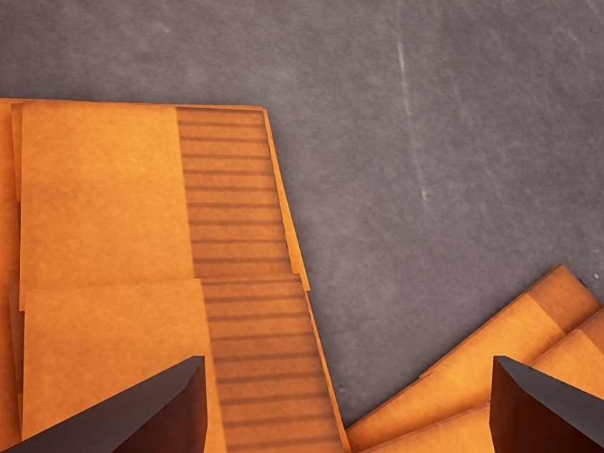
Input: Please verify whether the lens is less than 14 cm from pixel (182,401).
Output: Yes.
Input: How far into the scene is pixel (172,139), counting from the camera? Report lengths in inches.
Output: About 11.1 in.
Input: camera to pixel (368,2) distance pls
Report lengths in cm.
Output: About 37.3 cm.
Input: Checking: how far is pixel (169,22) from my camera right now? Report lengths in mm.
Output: About 332 mm.
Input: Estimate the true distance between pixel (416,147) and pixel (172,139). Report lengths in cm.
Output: About 10.3 cm.
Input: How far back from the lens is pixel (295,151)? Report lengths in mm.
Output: About 311 mm.
